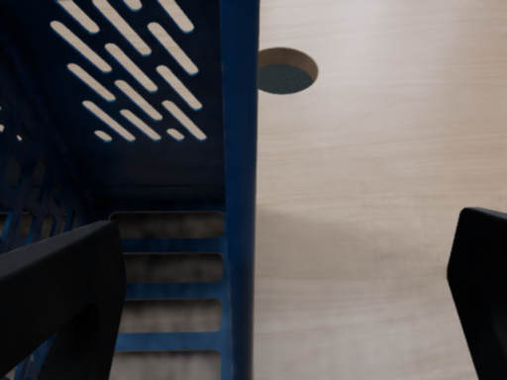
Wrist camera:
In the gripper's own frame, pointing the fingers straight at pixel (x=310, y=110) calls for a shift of 3.0 centimeters right and 4.5 centimeters down.
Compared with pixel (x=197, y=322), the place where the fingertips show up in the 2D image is higher.
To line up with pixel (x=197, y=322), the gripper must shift left.
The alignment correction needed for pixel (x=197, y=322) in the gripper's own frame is 3.2 centimeters left and 11.2 centimeters down.
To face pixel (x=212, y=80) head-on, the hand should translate 2.1 centimeters left and 0.1 centimeters up.
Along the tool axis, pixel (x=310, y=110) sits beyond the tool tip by 21.9 centimeters.
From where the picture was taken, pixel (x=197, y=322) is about 22.2 centimeters away.
